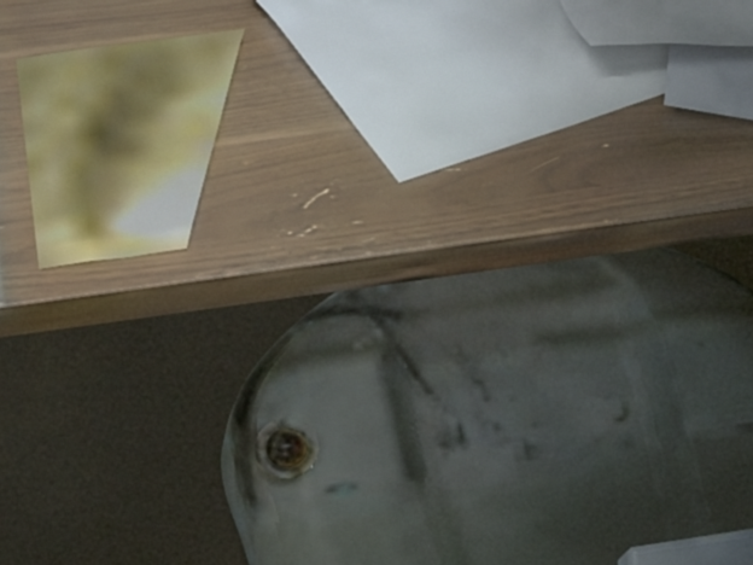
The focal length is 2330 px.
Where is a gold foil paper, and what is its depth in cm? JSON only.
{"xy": [91, 188], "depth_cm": 134.6}
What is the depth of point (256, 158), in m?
1.37
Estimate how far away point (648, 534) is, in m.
2.22
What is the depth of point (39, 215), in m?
1.34
